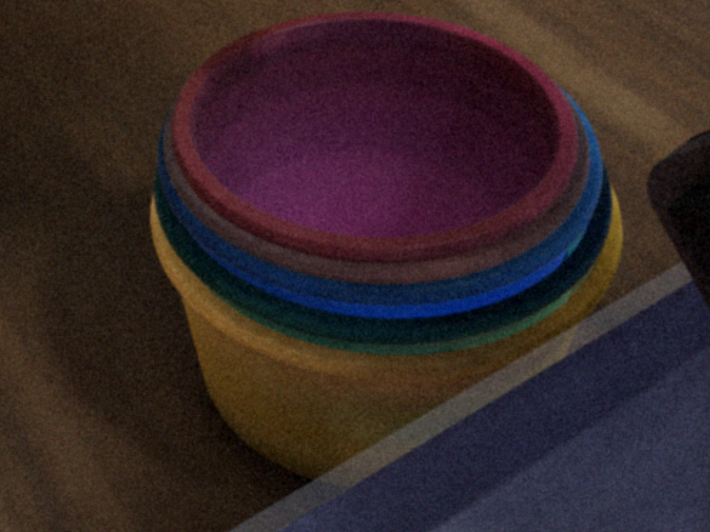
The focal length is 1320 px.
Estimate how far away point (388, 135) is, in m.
0.272
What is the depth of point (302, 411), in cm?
23.3
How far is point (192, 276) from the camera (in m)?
0.231
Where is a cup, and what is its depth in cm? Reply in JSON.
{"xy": [385, 132], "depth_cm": 27.2}
